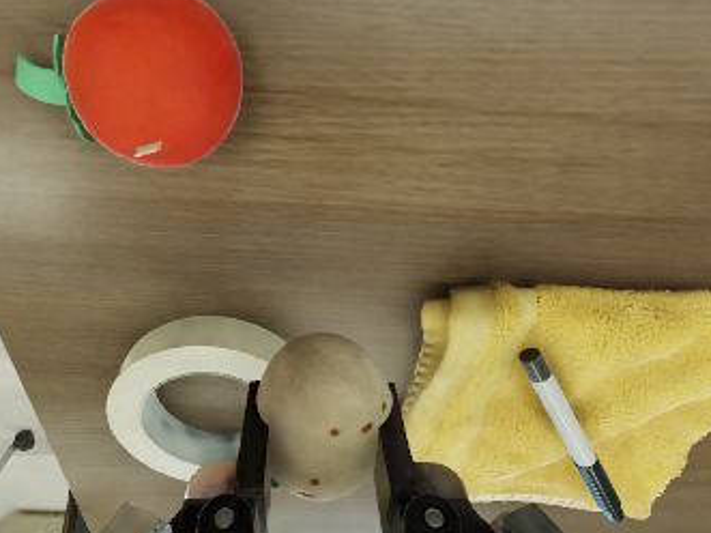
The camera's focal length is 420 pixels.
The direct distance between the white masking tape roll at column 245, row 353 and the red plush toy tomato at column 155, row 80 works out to 126 mm.
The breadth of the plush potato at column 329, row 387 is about 35 mm.
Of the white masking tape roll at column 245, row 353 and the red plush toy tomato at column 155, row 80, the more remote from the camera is the white masking tape roll.
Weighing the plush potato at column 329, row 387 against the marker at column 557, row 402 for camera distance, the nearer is the plush potato.
